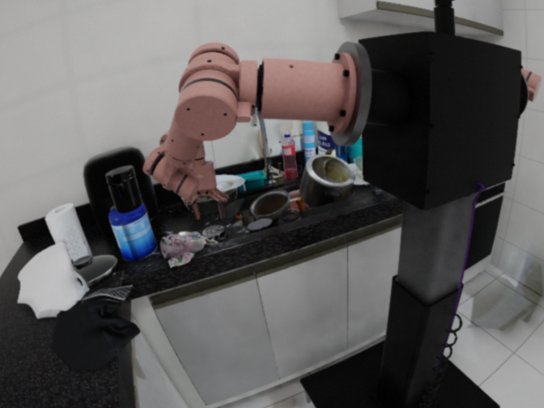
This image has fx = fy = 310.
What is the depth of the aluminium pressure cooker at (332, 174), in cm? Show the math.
True size ≈ 22.1 cm
Endpoints: (300, 184), (353, 169)
Size in pixels = √((353 − 300)² + (184 − 169)²) = 55 px
Depth = focal length × true size ÷ size in pixels = 310 × 22.1 ÷ 55 = 124.6 cm
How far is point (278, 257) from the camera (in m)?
1.056
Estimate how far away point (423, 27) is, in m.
1.556
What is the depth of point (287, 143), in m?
1.364
